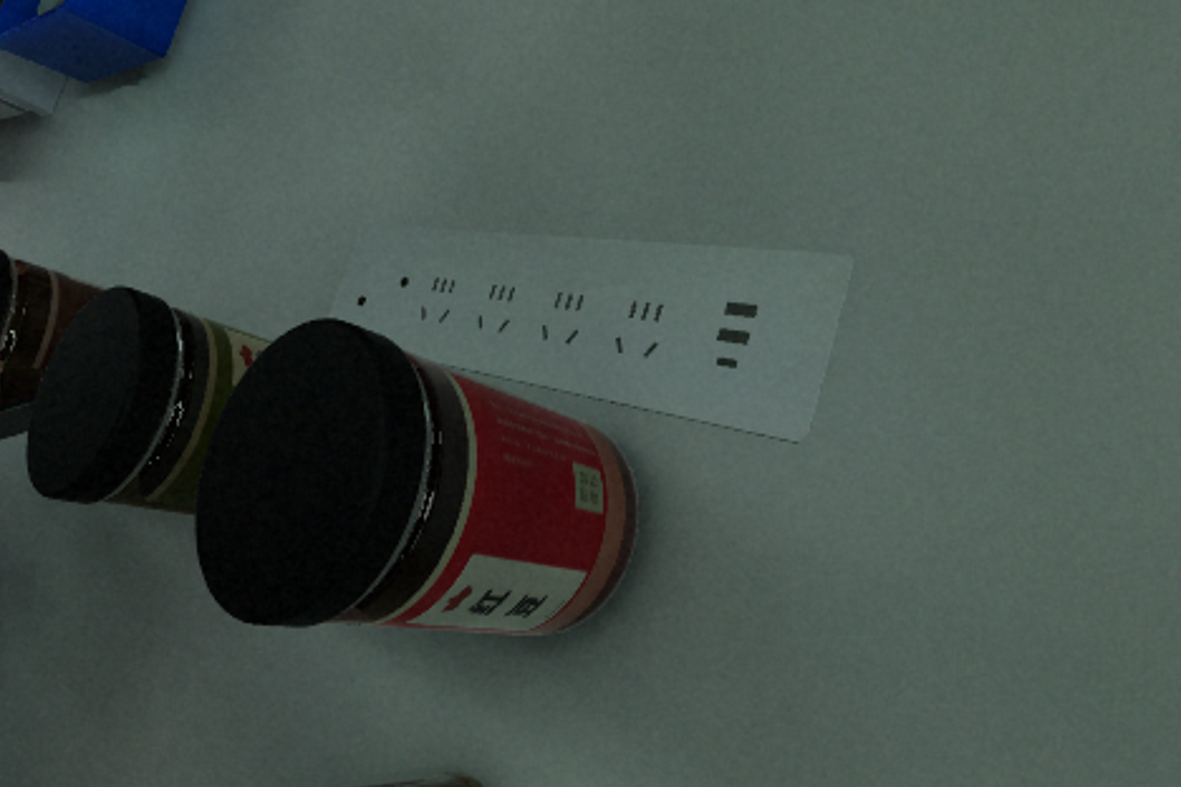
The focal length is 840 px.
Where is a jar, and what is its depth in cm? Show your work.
Position in the image: (508, 515)
Edge pixels: (467, 630), (532, 398)
Apparent span = sqrt((532 - 467)**2 + (630 - 398)**2) = 241 px
Physical span ~ 7.6 cm
Depth = focal length * physical span / apparent span = 840 * 7.6 / 241 = 26.5 cm
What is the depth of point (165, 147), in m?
0.665
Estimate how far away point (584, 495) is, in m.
0.273
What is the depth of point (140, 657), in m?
0.470
